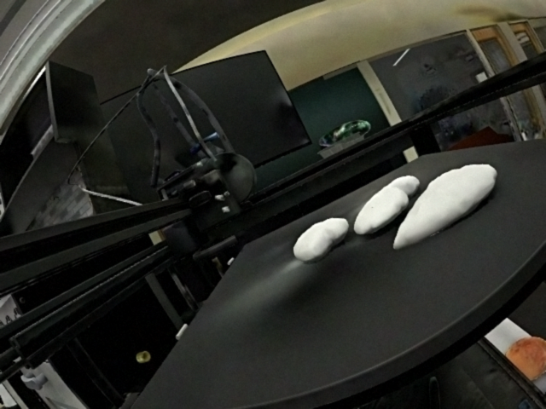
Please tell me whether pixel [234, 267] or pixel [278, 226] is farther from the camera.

pixel [278, 226]

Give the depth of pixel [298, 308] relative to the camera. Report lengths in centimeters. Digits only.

8.5

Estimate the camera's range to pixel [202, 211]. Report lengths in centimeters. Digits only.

25.6

